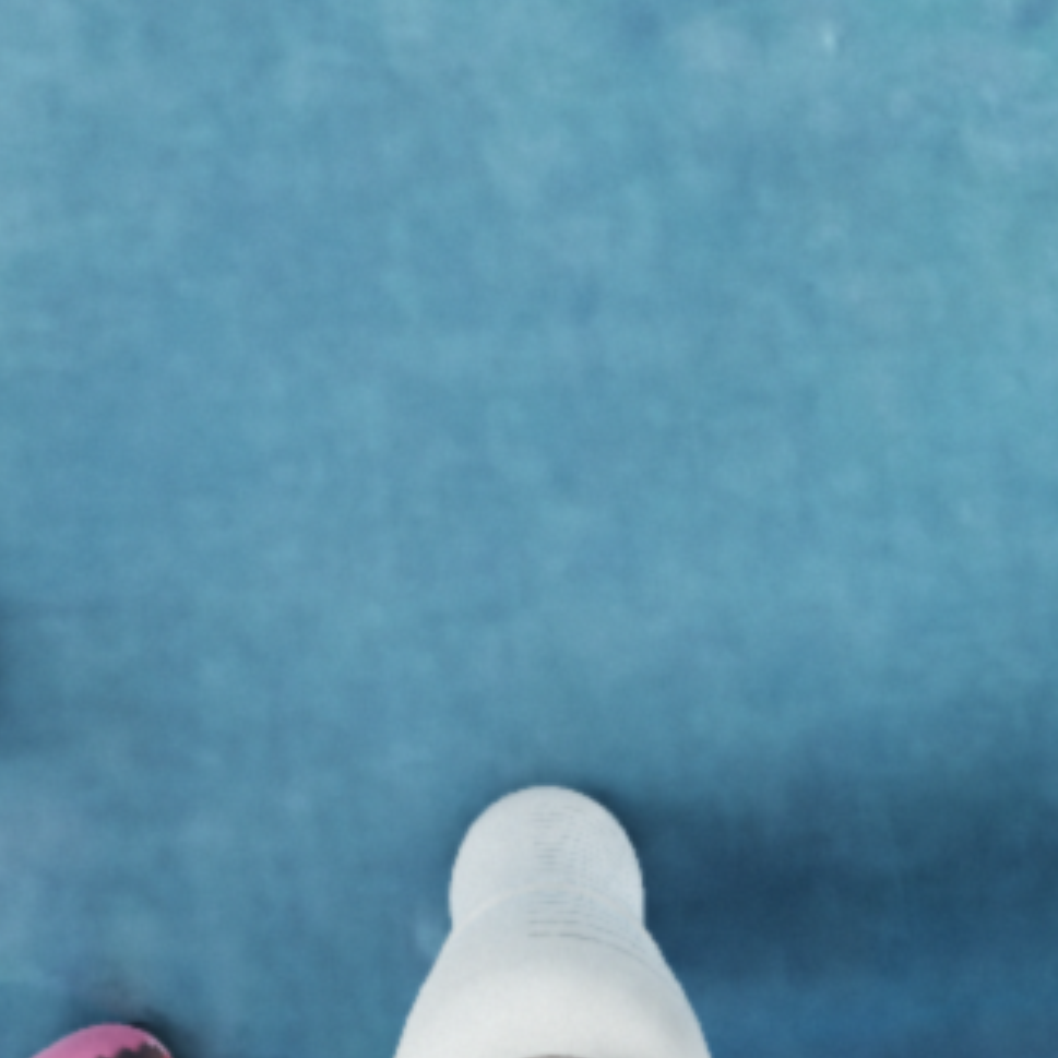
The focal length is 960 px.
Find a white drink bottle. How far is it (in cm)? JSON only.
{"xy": [542, 895], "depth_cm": 22.9}
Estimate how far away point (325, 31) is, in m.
0.39
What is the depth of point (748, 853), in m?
0.35
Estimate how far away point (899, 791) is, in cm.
35.6
